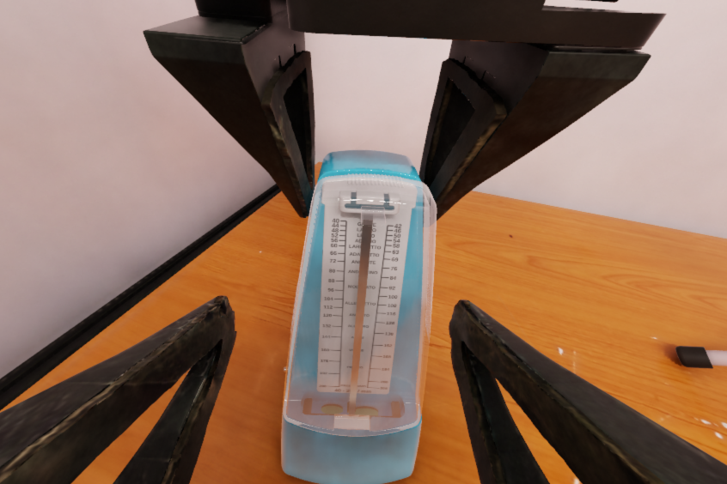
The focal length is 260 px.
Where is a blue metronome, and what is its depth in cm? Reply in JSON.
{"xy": [324, 456], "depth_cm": 15.2}
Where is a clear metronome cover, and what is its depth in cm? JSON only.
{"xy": [353, 354], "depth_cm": 10.6}
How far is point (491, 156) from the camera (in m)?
0.075
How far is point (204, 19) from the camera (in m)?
0.065
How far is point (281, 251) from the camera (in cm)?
35.7
